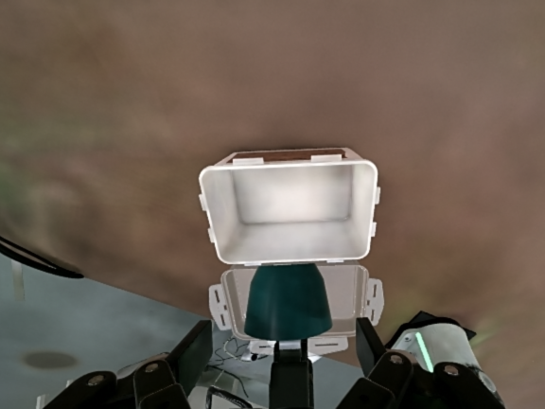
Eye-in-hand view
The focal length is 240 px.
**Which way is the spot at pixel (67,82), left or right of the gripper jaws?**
left

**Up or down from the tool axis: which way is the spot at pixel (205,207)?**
up

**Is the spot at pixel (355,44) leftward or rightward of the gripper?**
right

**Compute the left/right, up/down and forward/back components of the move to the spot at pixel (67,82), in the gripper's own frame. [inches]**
left 13 in, then up 10 in, then forward 7 in

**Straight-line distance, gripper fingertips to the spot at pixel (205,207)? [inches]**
8 in

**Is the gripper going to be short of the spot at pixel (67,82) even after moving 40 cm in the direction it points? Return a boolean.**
false

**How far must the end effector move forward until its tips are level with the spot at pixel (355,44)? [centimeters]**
17 cm

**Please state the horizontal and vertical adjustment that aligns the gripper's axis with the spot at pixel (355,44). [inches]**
right 3 in, then up 11 in

